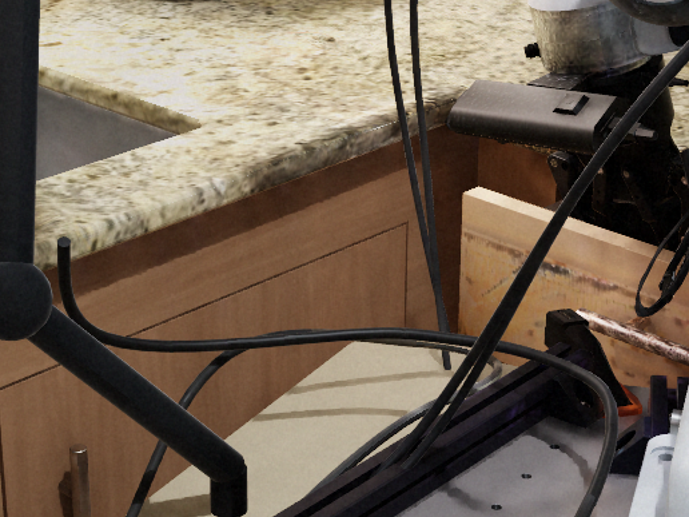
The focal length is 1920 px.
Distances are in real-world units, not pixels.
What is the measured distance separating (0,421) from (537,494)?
383mm

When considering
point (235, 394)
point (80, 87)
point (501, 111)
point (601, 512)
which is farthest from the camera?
point (80, 87)

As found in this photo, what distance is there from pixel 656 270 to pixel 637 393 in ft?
0.456

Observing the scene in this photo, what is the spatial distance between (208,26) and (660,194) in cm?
49.2

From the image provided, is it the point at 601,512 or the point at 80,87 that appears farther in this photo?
the point at 80,87

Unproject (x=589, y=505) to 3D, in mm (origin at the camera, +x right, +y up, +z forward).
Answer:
(122, -123, 956)

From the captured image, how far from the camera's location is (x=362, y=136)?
4.626 feet

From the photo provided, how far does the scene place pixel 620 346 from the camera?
134.2 centimetres

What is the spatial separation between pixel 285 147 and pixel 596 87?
0.233m

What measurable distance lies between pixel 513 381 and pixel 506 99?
224mm

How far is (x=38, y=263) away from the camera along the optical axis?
3.977 ft

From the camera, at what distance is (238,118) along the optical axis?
4.704 feet

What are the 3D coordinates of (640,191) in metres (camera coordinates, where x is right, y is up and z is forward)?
(0.203, 0.046, 1.319)

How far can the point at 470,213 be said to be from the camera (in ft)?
4.613

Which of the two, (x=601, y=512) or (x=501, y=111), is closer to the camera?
(x=601, y=512)

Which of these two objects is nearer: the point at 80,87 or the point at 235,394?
the point at 235,394

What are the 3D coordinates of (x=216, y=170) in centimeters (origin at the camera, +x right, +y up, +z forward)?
(-8.9, 6.1, 133.4)

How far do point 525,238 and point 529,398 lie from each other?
0.267 m

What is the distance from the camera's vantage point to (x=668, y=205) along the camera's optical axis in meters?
1.329

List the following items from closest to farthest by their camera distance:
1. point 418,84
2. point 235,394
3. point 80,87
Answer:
point 418,84
point 235,394
point 80,87

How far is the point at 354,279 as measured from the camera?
1482 millimetres

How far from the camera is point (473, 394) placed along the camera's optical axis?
1124mm

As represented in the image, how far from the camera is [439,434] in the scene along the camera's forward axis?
1.091 meters
